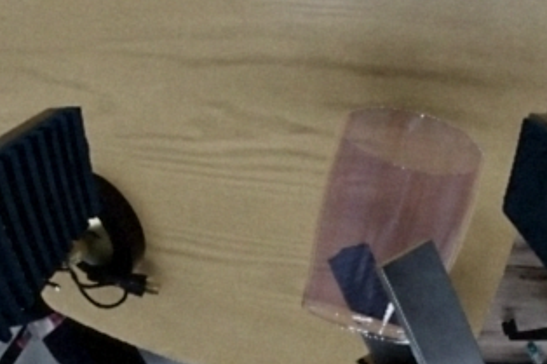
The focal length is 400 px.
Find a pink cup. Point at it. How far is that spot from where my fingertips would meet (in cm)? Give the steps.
Where the fingertips would meet: at (300, 164), depth ≈ 7.5 cm
Pink cup: at (398, 178), depth ≈ 15.3 cm
Forward = object depth - fingertip depth = 15.3 - 7.5 = 7.8 cm
Right of the fingertips ≈ 3.7 cm
Down from the fingertips ≈ 0.8 cm
Straight-line distance = sqrt(forward^2 + right^2 + down^2) = sqrt(7.8^2 + 3.7^2 + 0.8^2) = 8.7 cm
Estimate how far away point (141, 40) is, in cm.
28.9
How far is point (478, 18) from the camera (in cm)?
22.5
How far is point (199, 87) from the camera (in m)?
0.292
